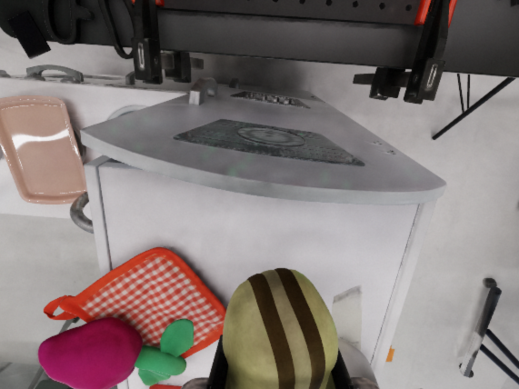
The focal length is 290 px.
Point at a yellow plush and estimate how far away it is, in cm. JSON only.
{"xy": [277, 349], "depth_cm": 10.9}
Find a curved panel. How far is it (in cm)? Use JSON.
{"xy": [194, 134], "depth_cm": 21.0}
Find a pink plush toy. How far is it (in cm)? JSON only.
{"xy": [98, 341], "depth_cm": 22.0}
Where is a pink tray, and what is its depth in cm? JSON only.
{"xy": [48, 135], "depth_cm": 55.9}
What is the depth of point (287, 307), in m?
0.120
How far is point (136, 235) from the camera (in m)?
0.225
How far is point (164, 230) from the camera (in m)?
0.223
